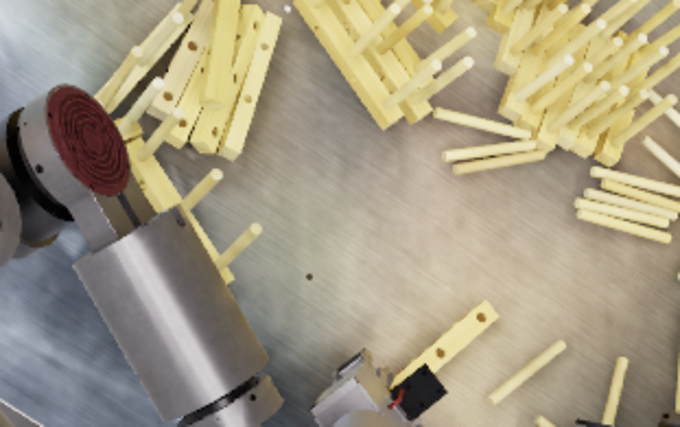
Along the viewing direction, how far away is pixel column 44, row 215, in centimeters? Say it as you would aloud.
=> Ninety-four centimetres.
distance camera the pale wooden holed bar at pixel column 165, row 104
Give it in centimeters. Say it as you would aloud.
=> One hundred thirty-three centimetres.
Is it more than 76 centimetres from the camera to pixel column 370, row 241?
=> Yes.
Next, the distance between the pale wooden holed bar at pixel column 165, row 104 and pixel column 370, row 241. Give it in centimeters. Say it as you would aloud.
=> Twenty-one centimetres.
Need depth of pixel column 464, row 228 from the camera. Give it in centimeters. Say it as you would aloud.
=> One hundred forty-three centimetres.
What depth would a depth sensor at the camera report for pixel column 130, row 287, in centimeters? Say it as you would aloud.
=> Ninety-three centimetres.
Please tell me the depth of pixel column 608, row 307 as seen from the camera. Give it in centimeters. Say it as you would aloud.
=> One hundred forty-six centimetres.
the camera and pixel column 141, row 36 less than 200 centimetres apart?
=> Yes.
